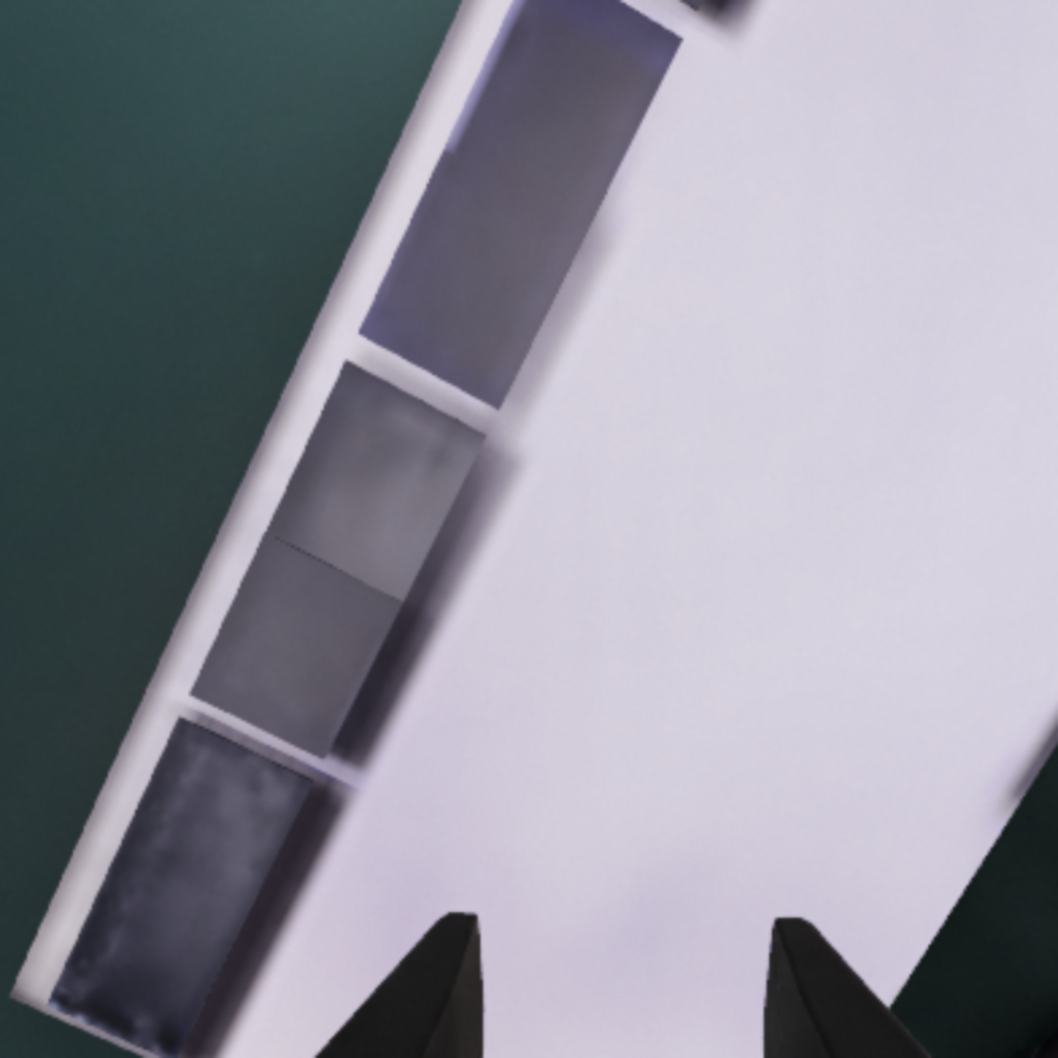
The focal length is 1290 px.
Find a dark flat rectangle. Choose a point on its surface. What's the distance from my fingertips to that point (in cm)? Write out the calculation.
Where the fingertips would meet: pixel (625, 968), depth ~ 11.6 cm
Dark flat rectangle: pixel (554, 128), depth ~ 12.9 cm
Forward = object depth - fingertip depth = 12.9 - 11.6 = 1.3 cm
Right of the fingertips ~ -0.7 cm
Down from the fingertips ~ -8.1 cm
Total distance = sqrt(forward**2 + right**2 + down**2) = sqrt(1.3**2 + (-0.7)**2 + (-8.1)**2) = 8.2 cm
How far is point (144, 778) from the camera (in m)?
0.146
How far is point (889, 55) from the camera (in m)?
0.128
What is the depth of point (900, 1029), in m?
0.089
